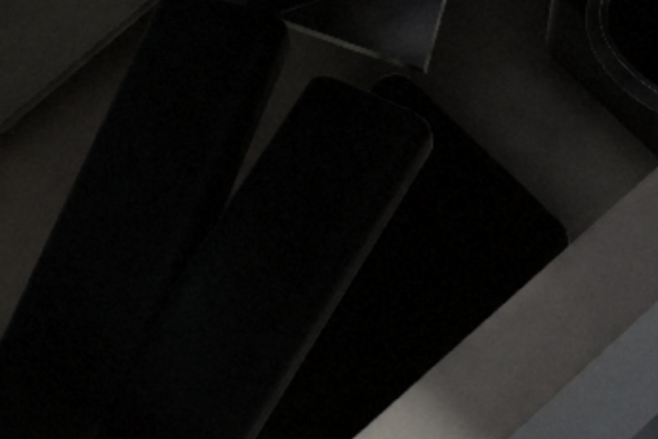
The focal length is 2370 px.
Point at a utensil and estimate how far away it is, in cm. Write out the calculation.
Location: (178, 289)
Opposite edges: (93, 141), (364, 260)
Apparent size = √((364 - 93)² + (260 - 141)²) = 296 px
Physical size ≈ 4.5 cm
Distance from the camera = focal length · physical size / apparent size = 2370 · 4.5 / 296 = 36.0 cm
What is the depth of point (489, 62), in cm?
41.5
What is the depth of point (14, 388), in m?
0.333
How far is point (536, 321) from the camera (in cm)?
31.1
